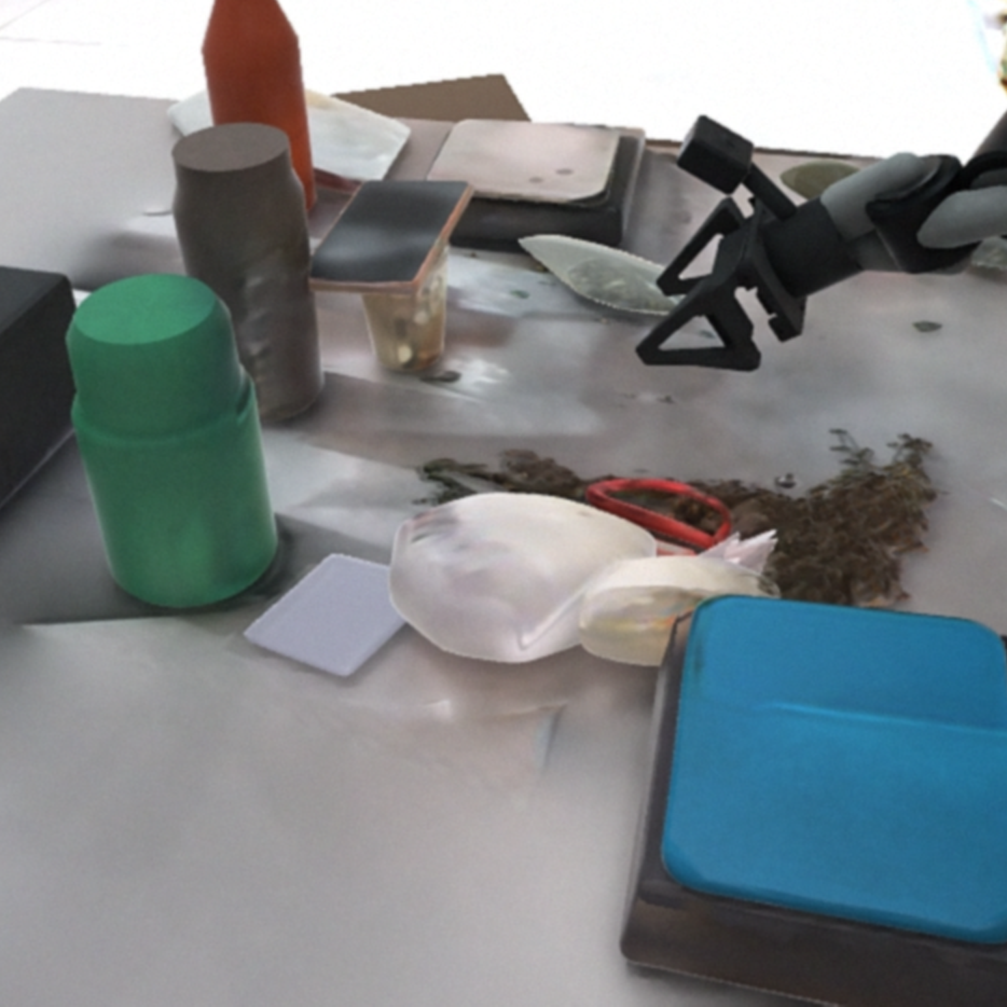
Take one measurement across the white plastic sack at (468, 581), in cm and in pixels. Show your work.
True size ≈ 26.0 cm
Edge pixels: (292, 587), (760, 573)
Size in pixels = √((760 − 292)² + (587 − 573)²) = 468 px
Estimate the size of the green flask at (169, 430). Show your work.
True size ≈ 19.2 cm
Edge pixels: (131, 277), (212, 602)
Size in pixels = √((212 − 131)² + (602 − 277)²) = 335 px
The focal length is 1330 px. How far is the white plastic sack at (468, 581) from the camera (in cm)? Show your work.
Depth = focal length × true size / size in pixels = 1330 × 26.0 / 468 = 73.9 cm
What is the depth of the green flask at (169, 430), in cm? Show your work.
Depth = focal length × true size / size in pixels = 1330 × 19.2 / 335 = 76.2 cm
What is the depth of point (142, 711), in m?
0.72
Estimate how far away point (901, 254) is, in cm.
80.0
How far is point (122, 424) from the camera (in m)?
0.71
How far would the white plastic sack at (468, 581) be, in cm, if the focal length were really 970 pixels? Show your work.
Depth = focal length × true size / size in pixels = 970 × 26.0 / 468 = 53.9 cm
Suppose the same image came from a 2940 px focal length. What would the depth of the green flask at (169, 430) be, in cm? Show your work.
Depth = focal length × true size / size in pixels = 2940 × 19.2 / 335 = 168.5 cm
